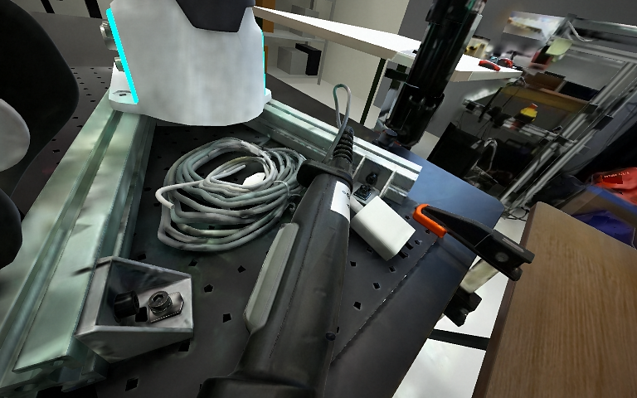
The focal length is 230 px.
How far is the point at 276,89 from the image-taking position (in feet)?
1.829

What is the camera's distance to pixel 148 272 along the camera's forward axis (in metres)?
0.138

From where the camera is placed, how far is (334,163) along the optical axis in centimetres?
21.5

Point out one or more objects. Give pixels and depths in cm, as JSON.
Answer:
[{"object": "white charger", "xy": [378, 226], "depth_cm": 20.1}]

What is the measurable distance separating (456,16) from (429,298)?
1.042ft

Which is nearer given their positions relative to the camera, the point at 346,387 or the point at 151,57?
the point at 346,387

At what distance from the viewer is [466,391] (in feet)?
2.570

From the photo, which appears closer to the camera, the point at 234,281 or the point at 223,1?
the point at 234,281

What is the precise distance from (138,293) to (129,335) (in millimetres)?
40

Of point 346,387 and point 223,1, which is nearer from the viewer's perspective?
point 346,387

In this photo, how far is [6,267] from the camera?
0.109 metres

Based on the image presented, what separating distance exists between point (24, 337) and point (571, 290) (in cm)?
43.6

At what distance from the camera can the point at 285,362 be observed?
0.328 feet

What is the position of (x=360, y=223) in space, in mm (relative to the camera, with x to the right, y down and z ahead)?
(37, 22, 203)

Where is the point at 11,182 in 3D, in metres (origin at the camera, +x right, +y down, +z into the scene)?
(-0.165, -0.009, 0.124)

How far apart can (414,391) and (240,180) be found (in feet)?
2.999

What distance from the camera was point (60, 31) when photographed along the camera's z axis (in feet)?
1.878

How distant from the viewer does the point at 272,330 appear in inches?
4.29
